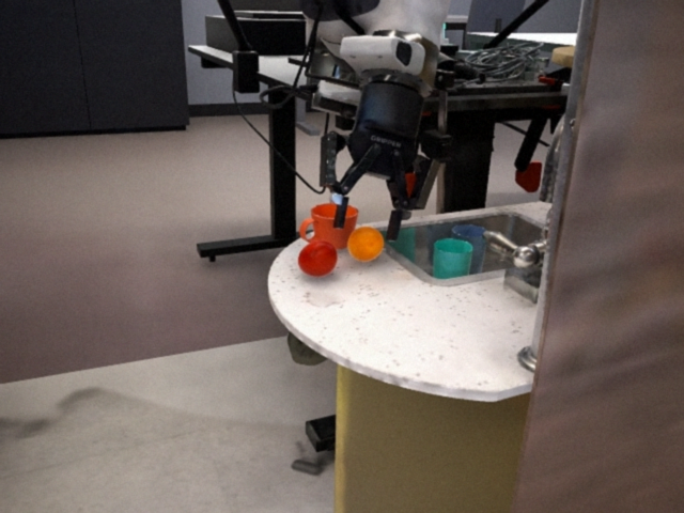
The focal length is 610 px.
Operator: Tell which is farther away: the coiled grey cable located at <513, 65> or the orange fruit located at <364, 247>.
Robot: the coiled grey cable
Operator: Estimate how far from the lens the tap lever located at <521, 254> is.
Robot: approximately 618 mm
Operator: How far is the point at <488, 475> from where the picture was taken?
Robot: approximately 579 mm
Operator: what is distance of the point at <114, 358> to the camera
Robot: approximately 1517 mm
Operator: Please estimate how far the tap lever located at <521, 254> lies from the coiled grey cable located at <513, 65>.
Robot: approximately 565 mm
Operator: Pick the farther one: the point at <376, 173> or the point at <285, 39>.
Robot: the point at <285, 39>
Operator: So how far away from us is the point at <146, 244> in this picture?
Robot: approximately 2204 mm
